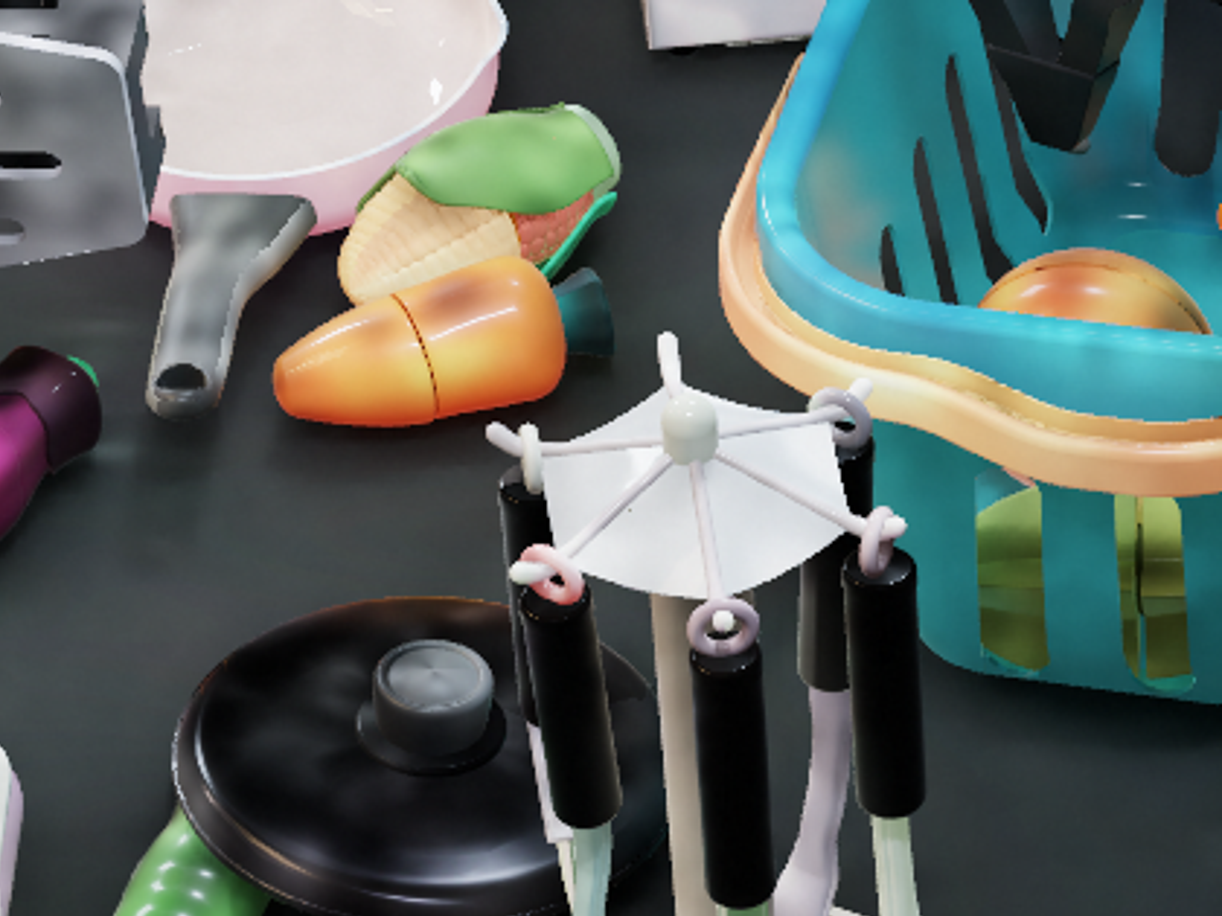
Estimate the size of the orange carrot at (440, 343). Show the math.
Physical span ≈ 8.1 cm
Opposite edges: (273, 379), (610, 308)
Span in the image = sqrt((610 - 273)^2 + (379 - 308)^2) = 344 px
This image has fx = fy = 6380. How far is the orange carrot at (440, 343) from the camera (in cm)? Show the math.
Depth = focal length * physical span / span in the image = 6380 * 8.1 / 344 = 150.2 cm
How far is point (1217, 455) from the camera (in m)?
1.291
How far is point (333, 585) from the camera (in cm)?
147.8
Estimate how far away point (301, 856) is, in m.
1.379
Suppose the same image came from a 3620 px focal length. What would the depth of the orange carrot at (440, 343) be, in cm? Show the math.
Depth = focal length * physical span / span in the image = 3620 * 8.1 / 344 = 85.2 cm
